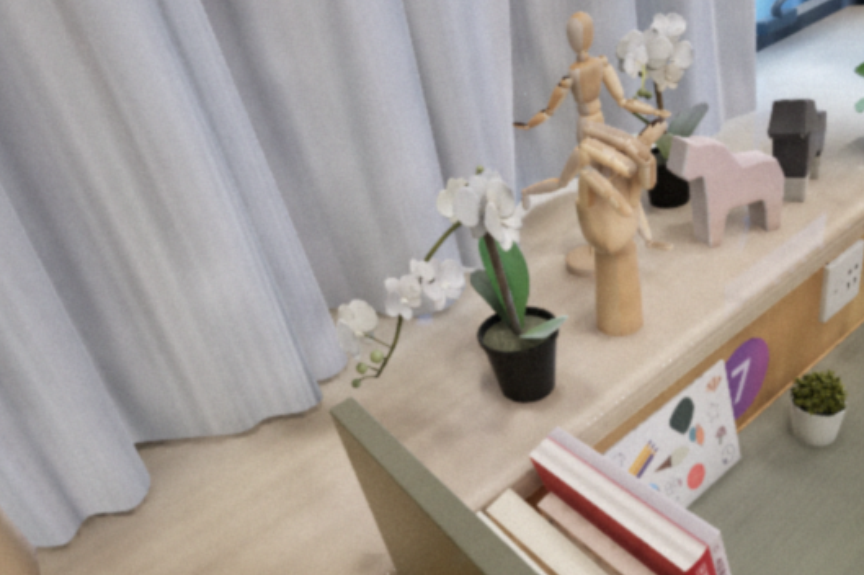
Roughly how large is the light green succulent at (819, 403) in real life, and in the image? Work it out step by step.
Real size ≈ 9.4 cm
Endpoints: (819, 372), (819, 445)
Size in the image = 445 - 372 = 73 px
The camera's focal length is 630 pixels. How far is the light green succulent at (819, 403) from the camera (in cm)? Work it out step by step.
Distance = focal length * real size / size in the image = 630 * 9.4 / 73 = 81.1 cm
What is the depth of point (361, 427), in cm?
40.5
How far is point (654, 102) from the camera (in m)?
1.14
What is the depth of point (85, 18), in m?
0.52
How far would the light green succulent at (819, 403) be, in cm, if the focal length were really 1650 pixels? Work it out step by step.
Distance = focal length * real size / size in the image = 1650 * 9.4 / 73 = 212.5 cm
